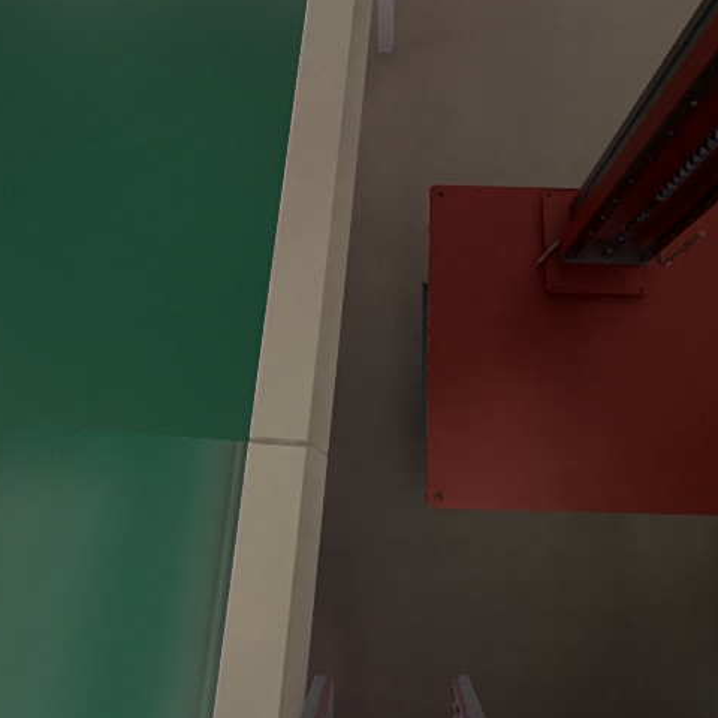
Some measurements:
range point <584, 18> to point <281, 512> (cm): 153
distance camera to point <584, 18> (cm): 129
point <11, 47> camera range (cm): 39
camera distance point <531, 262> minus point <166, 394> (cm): 53
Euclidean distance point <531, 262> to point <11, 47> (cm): 72
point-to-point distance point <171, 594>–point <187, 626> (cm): 2
